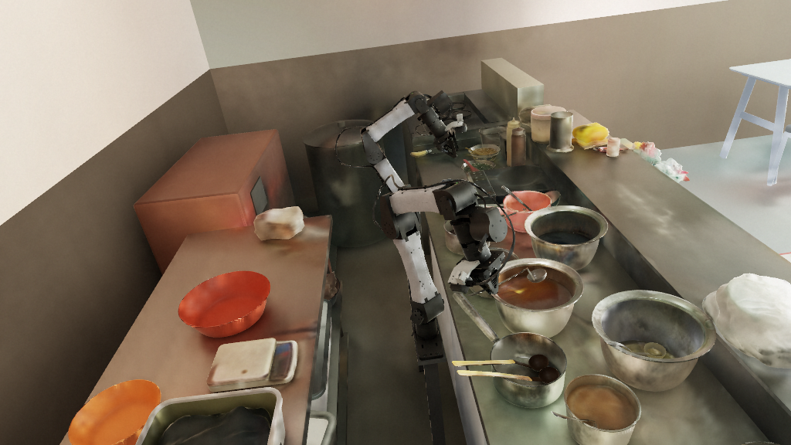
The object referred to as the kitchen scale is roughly 0.8ft long.
